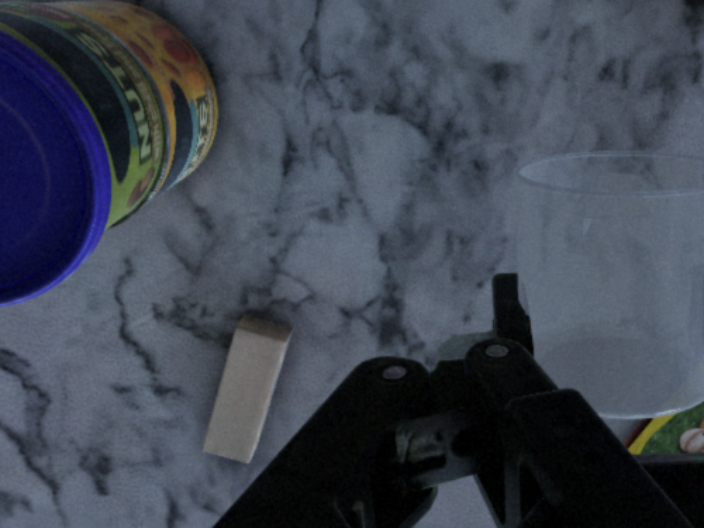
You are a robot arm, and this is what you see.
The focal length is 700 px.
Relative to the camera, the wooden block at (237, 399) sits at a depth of 14.5 inches.
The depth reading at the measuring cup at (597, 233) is 4.8 inches.
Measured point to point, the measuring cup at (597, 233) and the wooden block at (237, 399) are 10.9 inches apart.
